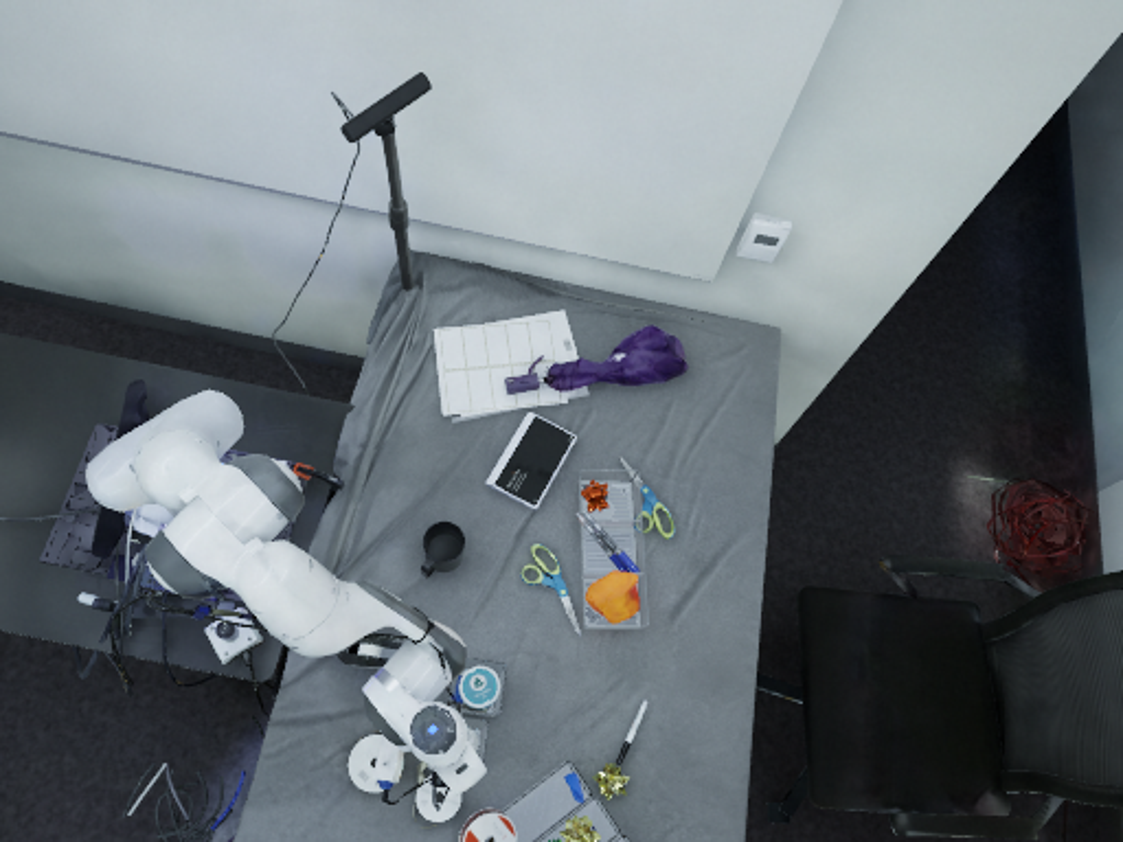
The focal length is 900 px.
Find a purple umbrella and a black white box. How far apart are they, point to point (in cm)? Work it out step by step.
Purple umbrella: pixel (641, 367), depth ≈ 200.1 cm
Black white box: pixel (547, 450), depth ≈ 195.0 cm
Difference across the image ≈ 27.8 cm
Depth difference = 200.1 - 195.0 = 5.1 cm
Distance = √(difference across the image² + depth difference²) = √(27.8² + 5.1²) = 28.3 cm
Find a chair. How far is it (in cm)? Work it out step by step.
Pixel: (876, 715)
Opposite edges: (936, 835), (946, 559)
Span in pixels = √((946 - 936)² + (835 - 559)²) = 276 px
True span ≈ 58.7 cm
Distance from the camera = focal length × true span / span in pixels = 900 × 58.7 / 276 = 191.4 cm
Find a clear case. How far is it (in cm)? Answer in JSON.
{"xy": [619, 496], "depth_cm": 193.9}
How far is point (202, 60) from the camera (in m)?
1.691
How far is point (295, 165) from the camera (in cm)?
192.6
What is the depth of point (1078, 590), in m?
1.889
